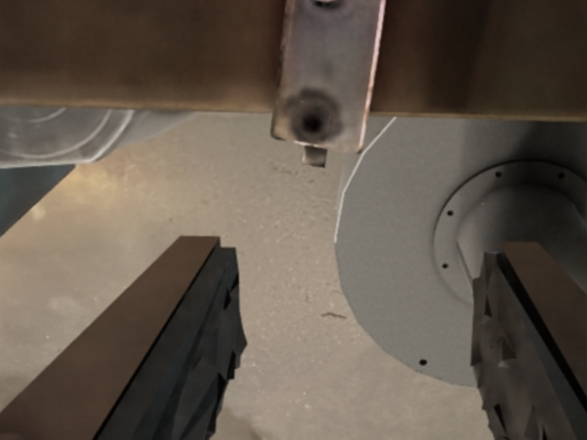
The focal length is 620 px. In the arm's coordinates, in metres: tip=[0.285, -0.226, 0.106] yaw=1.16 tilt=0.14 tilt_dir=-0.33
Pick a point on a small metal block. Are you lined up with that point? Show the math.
Small metal block: at (322, 57)
Spot straight below the gripper: (358, 129)
Error right in the picture ≈ -0.007 m
Error up in the picture ≈ 0.016 m
Picture right, in the arm's axes = (cos(yaw), sin(yaw)) = (cos(1.16), sin(1.16)) = (0.399, 0.917)
Picture up, in the arm's axes = (-sin(yaw), cos(yaw)) = (-0.917, 0.399)
Move = error right × picture right + error up × picture up = -0.007 × (0.399, 0.917) + 0.016 × (-0.917, 0.399) = (-0.017, 0.000) m
Target = tip + move = (0.285, -0.226) + (-0.017, 0.000) = (0.268, -0.226) m
Length of the move = √((-0.017)² + 0.000²) = 0.017 m
Lined up (within 0.02 m)? 0.017 < 0.02, so yes
